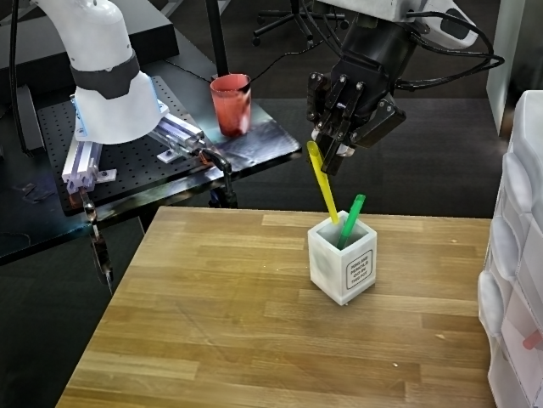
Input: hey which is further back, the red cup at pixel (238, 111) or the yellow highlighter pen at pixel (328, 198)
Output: The red cup
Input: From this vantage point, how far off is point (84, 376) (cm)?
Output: 69.4 cm
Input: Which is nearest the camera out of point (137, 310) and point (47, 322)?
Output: Point (137, 310)
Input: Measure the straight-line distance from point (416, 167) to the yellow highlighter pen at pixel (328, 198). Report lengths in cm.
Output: 168.7 cm
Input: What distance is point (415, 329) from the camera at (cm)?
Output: 70.2 cm
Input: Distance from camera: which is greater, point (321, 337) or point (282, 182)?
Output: Point (282, 182)
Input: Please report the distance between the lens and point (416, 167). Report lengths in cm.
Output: 224.6 cm
